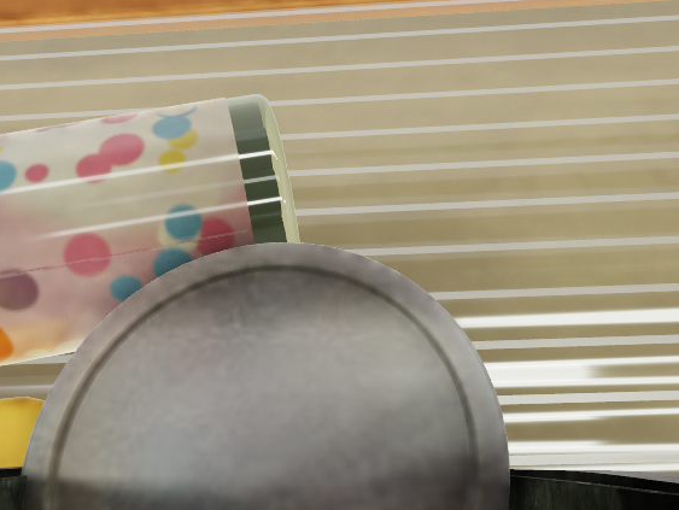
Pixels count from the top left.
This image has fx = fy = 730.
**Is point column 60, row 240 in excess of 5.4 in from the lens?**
no

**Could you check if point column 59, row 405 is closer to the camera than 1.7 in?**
no

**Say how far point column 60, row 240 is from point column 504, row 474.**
about 2.7 in

